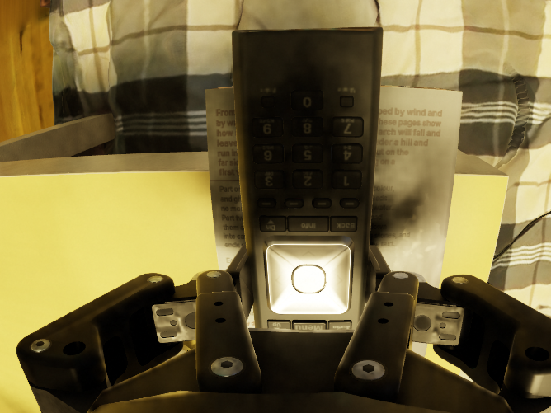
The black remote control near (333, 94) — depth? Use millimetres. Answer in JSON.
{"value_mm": 115}
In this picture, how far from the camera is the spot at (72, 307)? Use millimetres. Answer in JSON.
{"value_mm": 235}
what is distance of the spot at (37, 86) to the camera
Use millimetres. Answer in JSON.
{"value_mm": 1297}
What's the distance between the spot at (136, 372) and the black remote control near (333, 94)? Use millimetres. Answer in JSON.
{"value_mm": 108}
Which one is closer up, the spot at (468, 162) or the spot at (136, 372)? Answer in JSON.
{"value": "spot at (136, 372)"}
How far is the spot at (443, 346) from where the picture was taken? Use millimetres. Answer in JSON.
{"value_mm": 102}
